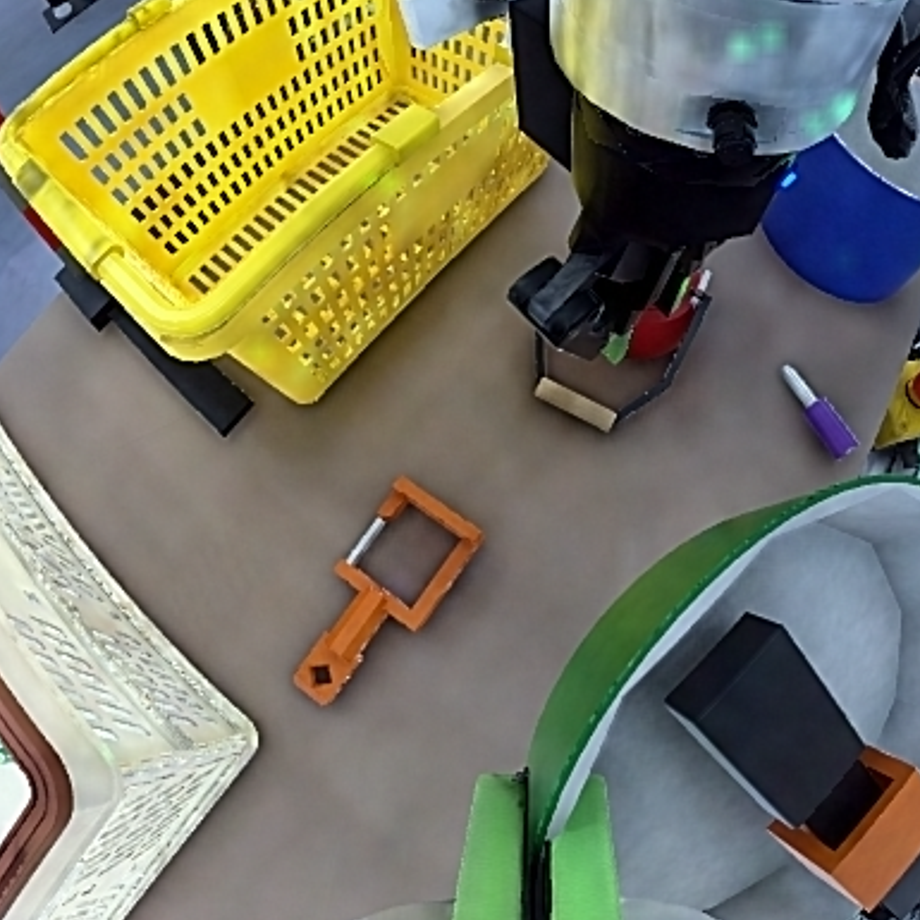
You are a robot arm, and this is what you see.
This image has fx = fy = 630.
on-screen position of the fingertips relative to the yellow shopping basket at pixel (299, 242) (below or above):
below
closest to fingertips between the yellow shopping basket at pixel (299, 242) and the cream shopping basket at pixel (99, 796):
the cream shopping basket
